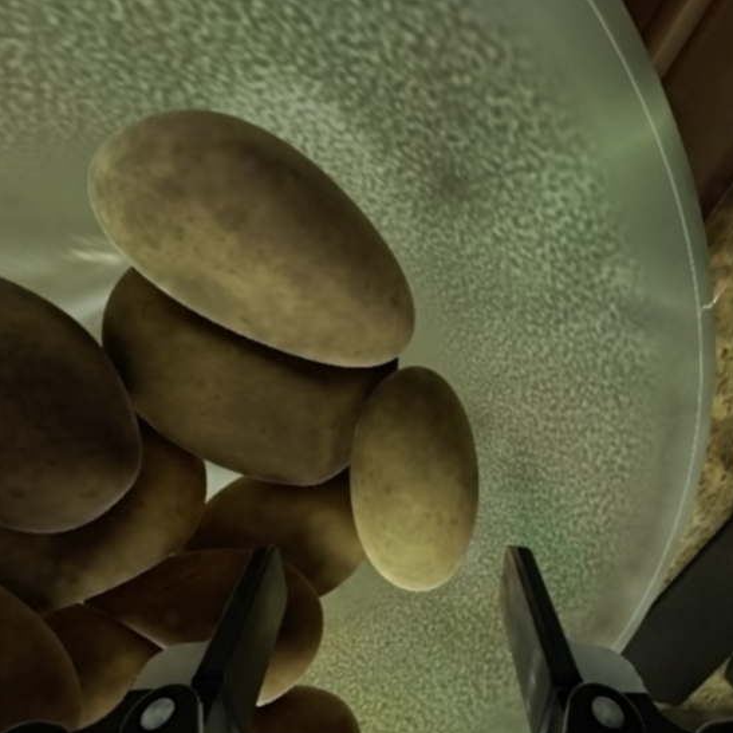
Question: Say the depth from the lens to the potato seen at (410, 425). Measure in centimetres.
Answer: 12.0cm

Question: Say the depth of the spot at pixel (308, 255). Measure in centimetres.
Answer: 9.5cm

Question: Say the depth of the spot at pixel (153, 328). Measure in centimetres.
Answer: 11.5cm

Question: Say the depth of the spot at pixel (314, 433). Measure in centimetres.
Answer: 13.3cm

